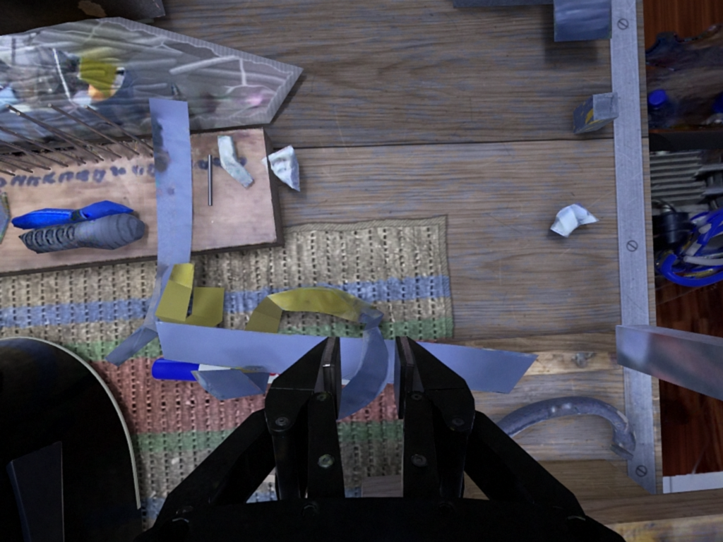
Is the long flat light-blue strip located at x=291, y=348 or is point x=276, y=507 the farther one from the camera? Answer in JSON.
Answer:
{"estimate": "long flat light-blue strip located at x=291, y=348"}
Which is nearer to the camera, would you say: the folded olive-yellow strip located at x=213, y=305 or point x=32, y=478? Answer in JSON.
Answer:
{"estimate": "point x=32, y=478"}
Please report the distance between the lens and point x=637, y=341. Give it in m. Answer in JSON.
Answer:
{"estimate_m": 0.155}
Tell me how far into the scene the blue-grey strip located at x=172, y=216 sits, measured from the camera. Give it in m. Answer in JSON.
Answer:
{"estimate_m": 0.211}
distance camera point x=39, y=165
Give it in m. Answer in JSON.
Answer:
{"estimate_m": 0.209}
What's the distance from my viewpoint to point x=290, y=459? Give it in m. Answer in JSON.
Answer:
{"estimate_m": 0.103}
